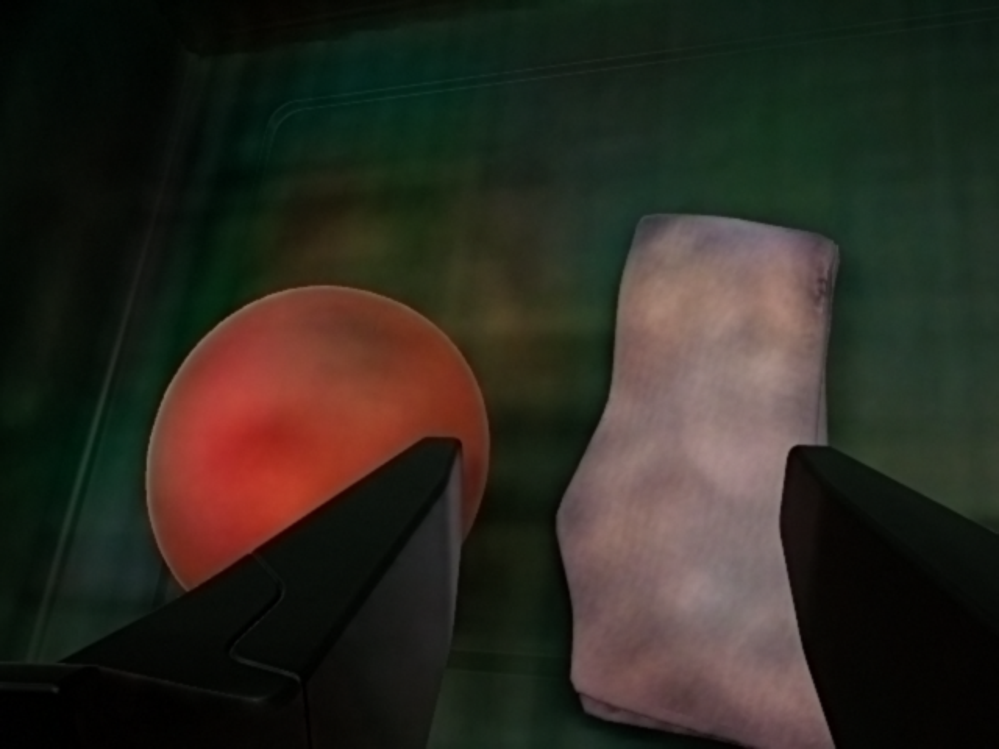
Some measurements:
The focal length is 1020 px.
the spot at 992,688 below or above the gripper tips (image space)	Below.
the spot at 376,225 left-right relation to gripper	Left.
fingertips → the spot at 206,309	195 millimetres.
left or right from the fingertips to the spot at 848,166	Right.
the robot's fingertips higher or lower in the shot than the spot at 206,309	Lower.
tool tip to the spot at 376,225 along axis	164 millimetres.
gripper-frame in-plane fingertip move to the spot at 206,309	Left 101 millimetres, then down 39 millimetres.
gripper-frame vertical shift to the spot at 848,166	Up 7 millimetres.
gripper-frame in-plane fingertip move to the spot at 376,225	Left 54 millimetres, then down 15 millimetres.
